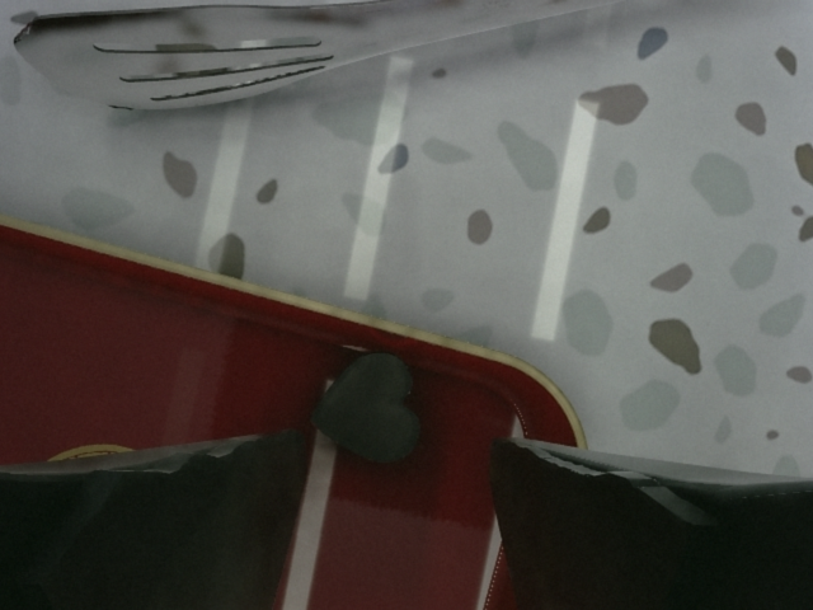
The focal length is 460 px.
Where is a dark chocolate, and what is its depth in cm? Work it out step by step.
Position in the image: (390, 436)
Edge pixels: (349, 450), (406, 365)
Size in the image = √((406 - 349)² + (450 - 365)²) = 102 px
Actual size ≈ 2.6 cm
Depth = focal length × actual size / size in the image = 460 × 2.6 / 102 = 11.7 cm
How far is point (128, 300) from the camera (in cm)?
12.9
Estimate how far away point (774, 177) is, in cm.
13.9
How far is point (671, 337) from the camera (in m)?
0.138
